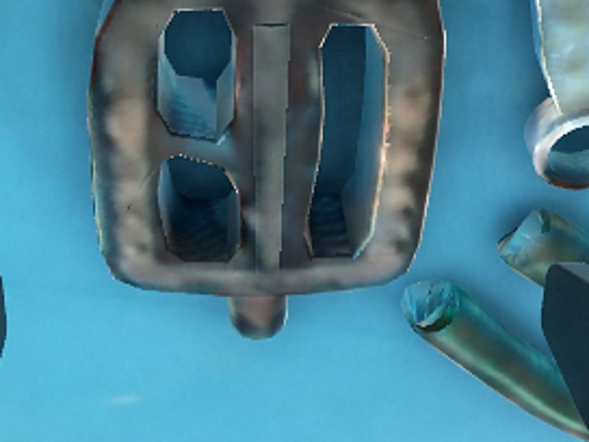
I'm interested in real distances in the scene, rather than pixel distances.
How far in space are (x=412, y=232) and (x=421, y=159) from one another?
1.9 cm

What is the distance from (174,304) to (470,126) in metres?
0.086

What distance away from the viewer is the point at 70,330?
0.202 metres

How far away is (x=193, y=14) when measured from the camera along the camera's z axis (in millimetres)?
139

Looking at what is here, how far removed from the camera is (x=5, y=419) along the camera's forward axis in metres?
0.230

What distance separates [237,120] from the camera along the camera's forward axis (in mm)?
132

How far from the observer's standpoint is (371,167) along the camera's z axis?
0.149 metres

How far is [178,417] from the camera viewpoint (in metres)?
0.234

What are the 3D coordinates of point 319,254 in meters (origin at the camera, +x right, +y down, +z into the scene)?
(0.005, 0.007, 0.159)

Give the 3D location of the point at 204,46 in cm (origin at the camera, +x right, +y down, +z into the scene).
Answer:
(-1.7, -3.4, 14.4)

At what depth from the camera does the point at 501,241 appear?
7.35 inches

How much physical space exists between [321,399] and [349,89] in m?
0.111

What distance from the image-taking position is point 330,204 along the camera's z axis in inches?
6.68

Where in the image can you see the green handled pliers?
(444,302)
